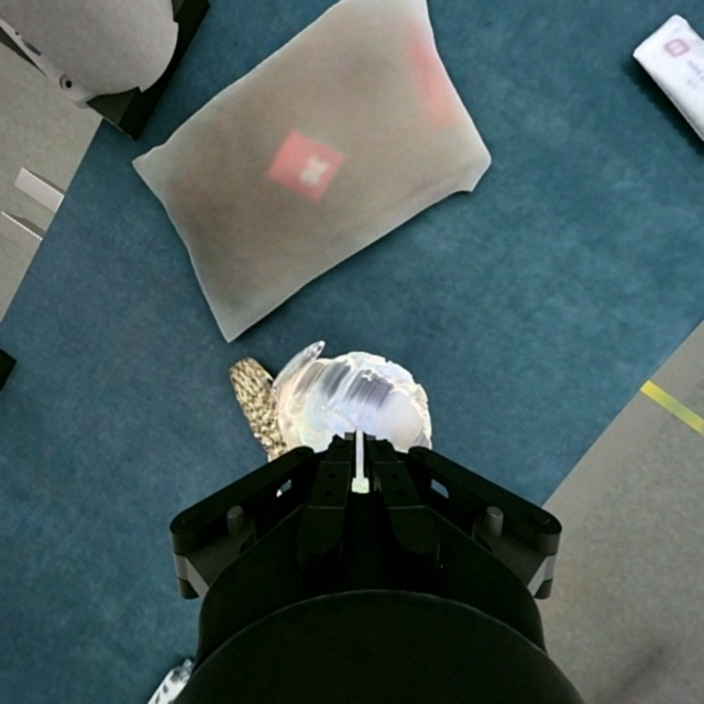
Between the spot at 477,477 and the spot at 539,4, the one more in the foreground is the spot at 477,477.
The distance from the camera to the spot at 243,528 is 8.9 cm.
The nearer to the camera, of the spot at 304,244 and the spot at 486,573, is the spot at 486,573.
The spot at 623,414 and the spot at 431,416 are 116.7 cm apart.
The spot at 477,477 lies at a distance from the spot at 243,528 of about 8.9 cm.
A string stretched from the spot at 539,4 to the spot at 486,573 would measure 48.3 cm.
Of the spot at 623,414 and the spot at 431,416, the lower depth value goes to the spot at 431,416.
